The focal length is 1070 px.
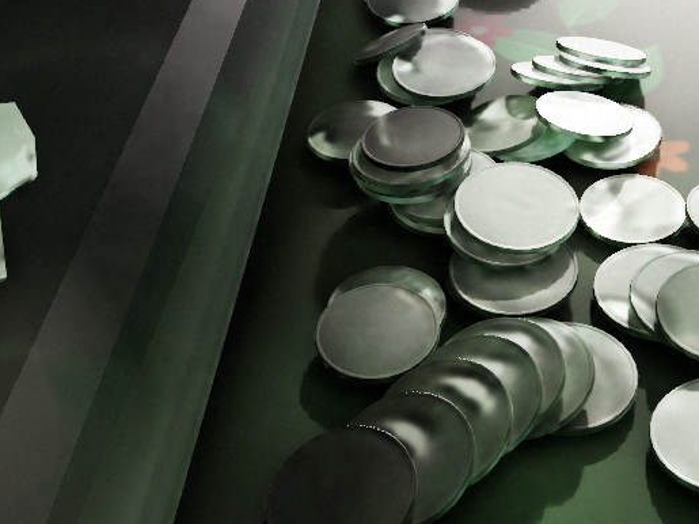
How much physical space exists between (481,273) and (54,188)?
0.262ft

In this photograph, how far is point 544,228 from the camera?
203 mm

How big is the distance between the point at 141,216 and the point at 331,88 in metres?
0.081

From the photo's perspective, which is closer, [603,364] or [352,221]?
[603,364]

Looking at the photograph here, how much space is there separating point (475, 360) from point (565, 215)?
0.132 ft

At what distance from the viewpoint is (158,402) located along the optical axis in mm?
176

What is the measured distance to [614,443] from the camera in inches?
6.94

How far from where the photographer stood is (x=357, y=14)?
0.943 feet

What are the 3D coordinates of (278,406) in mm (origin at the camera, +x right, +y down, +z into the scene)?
(-12, 25, 191)

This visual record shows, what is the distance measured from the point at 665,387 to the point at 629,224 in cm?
4.0

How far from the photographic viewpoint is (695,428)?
172 mm

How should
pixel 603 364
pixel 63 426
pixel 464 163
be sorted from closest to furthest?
1. pixel 63 426
2. pixel 603 364
3. pixel 464 163

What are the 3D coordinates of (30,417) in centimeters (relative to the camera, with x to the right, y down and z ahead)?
(-4.7, 2.3, 16.3)

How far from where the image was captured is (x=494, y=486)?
173 millimetres

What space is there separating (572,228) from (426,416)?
0.052 meters

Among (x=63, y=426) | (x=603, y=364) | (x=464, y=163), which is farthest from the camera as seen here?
(x=464, y=163)

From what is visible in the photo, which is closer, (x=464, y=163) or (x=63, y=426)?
(x=63, y=426)

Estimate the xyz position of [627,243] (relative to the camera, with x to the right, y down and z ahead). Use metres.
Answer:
(0.055, -0.004, 0.207)

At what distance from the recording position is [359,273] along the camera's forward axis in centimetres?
20.9

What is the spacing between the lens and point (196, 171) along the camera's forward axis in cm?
21.1

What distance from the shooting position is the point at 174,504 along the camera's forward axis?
0.170 m

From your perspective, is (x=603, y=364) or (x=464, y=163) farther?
(x=464, y=163)

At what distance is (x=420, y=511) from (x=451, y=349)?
32mm
